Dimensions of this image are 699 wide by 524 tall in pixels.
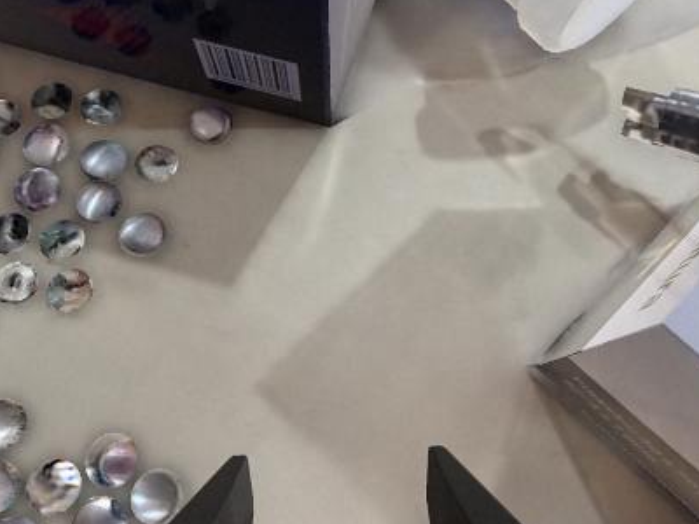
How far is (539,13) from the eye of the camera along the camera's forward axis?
0.245 m

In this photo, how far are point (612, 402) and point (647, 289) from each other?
0.156 ft

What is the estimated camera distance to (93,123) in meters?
0.270

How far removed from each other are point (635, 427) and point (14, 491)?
0.250m

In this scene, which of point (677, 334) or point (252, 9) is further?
point (252, 9)

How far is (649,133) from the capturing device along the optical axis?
0.246m

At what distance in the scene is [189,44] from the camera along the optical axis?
241mm

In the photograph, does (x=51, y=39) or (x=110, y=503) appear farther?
(x=51, y=39)

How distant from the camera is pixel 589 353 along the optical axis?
0.187 meters

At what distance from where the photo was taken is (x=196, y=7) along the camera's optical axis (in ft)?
0.716

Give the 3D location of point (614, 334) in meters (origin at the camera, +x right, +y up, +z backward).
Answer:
(0.087, -0.024, -0.173)

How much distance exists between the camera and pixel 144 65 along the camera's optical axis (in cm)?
26.7

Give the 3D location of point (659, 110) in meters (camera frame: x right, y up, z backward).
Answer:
(0.137, 0.066, -0.236)

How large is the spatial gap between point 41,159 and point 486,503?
0.264 meters

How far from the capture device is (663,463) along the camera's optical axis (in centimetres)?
20.7

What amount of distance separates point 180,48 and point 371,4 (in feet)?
0.349

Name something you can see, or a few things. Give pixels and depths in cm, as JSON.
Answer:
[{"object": "glossy disc", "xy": [9, 226], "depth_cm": 25.4}]

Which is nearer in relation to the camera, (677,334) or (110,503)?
(677,334)
